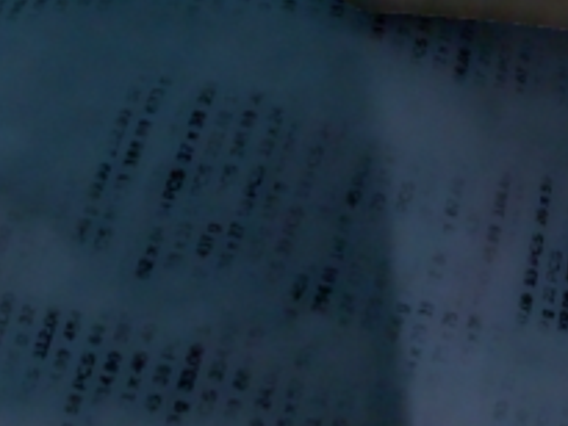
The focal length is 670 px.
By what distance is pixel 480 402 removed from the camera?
0.102 m

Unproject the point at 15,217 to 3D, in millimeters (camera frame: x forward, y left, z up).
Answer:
(105, 44, 0)

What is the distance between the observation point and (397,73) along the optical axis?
0.386 ft

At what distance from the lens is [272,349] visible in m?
0.103

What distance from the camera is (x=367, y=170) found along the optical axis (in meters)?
0.112

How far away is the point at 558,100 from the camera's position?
0.118m

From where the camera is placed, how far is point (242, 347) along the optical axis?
10.2 centimetres

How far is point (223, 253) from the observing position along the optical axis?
106 millimetres

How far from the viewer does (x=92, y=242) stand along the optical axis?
105 millimetres

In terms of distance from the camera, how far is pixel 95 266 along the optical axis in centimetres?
10.4
